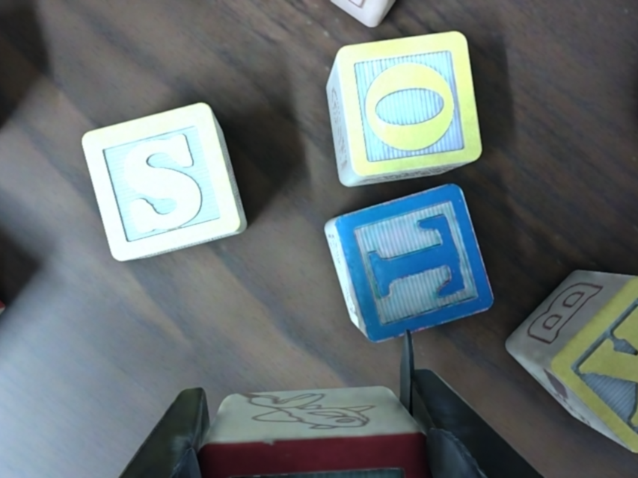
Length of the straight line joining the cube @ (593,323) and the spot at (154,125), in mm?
~108 mm
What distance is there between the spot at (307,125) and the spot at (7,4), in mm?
~86 mm
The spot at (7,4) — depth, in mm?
~170 mm
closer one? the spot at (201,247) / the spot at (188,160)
the spot at (188,160)
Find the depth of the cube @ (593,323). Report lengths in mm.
~149 mm
